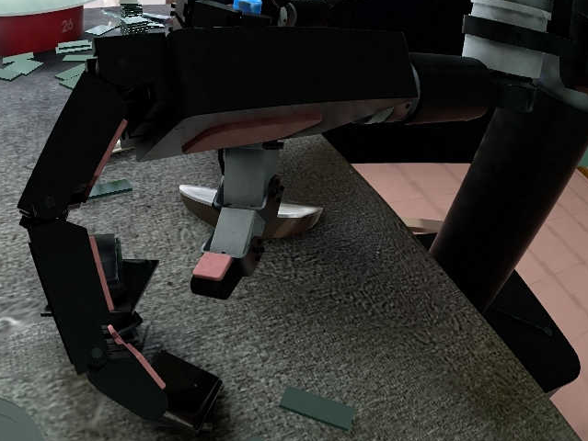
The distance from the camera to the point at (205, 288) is 11.4 inches.
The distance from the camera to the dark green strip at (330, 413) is 13.5 inches.
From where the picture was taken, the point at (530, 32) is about 11.8 inches away.
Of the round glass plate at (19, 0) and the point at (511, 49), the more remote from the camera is the round glass plate at (19, 0).
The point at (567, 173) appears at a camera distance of 25.3 inches.
